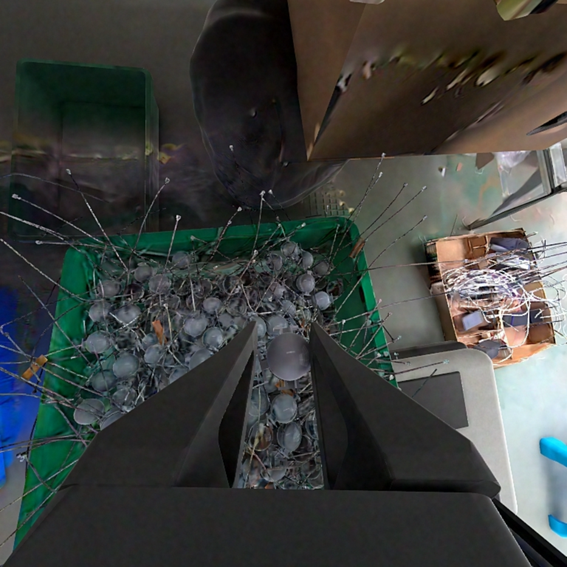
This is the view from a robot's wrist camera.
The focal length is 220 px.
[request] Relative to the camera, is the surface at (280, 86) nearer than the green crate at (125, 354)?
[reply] No
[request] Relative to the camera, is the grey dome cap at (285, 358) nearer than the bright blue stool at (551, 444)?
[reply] Yes
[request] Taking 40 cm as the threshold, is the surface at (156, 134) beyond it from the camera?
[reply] Yes
